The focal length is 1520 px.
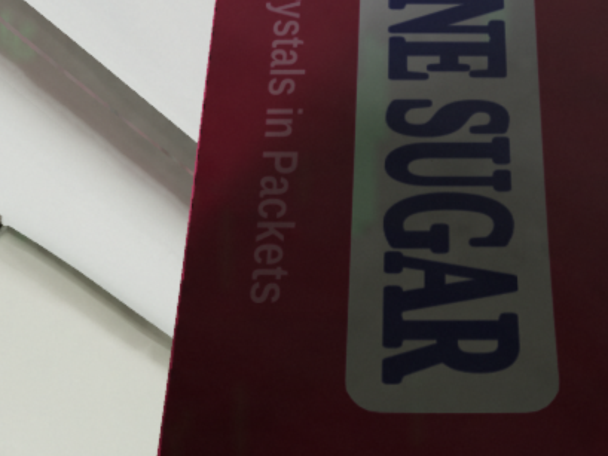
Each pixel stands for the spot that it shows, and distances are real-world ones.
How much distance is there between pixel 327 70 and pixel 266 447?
0.053 m

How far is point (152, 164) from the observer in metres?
0.319

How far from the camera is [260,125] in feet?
0.588

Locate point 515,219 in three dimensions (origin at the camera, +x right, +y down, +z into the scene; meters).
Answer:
(0.023, -0.001, 0.167)

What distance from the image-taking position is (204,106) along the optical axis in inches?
7.16

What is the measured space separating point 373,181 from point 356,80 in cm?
1.6

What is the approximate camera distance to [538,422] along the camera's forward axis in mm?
150

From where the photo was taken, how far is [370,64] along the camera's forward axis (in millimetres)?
184

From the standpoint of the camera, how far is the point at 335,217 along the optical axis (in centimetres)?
16.9

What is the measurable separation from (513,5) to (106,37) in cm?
11.7

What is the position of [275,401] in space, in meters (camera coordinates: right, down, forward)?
(-0.003, 0.018, 0.154)

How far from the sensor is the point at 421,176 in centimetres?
17.2

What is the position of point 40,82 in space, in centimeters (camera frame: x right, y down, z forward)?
(-5.0, -2.8, 30.0)

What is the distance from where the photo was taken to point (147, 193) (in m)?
0.317

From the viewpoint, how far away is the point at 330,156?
175 millimetres
